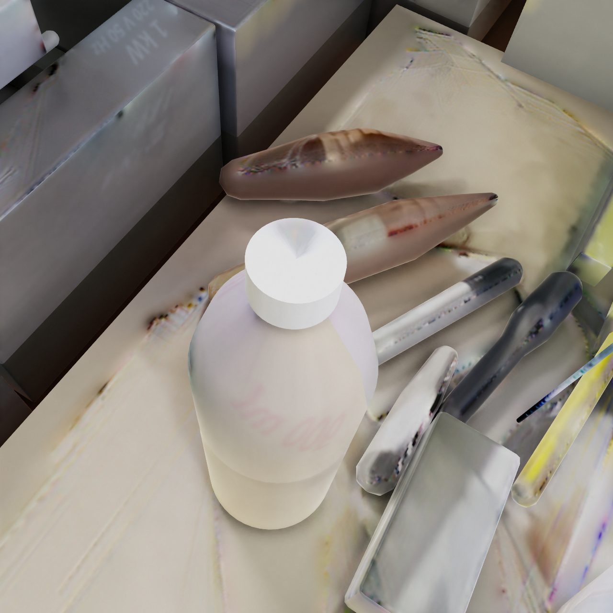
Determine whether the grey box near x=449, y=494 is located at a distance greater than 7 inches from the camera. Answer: yes
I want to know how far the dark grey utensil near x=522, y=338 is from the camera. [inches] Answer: 16.6
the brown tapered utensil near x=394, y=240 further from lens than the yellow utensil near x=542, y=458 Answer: yes
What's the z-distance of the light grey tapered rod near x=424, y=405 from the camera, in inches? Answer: 15.4
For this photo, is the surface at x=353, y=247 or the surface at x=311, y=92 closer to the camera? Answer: surface at x=353, y=247
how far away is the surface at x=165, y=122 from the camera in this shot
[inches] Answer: 17.1
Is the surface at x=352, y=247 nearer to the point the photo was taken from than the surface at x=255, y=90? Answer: yes
